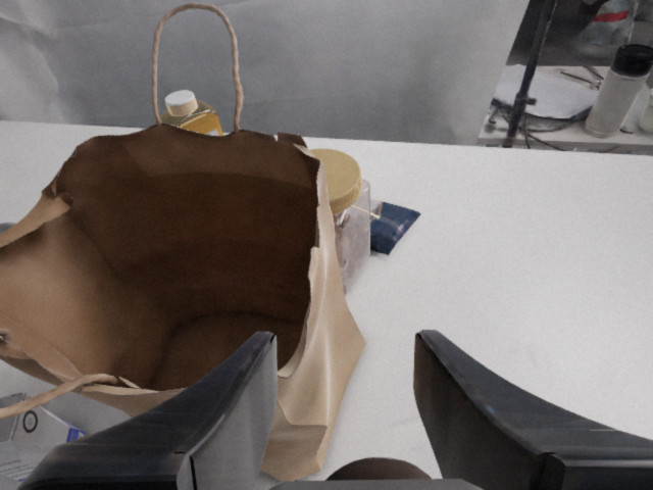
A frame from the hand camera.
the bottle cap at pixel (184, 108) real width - 4.1 centimetres
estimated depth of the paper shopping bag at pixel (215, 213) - 38.1 centimetres
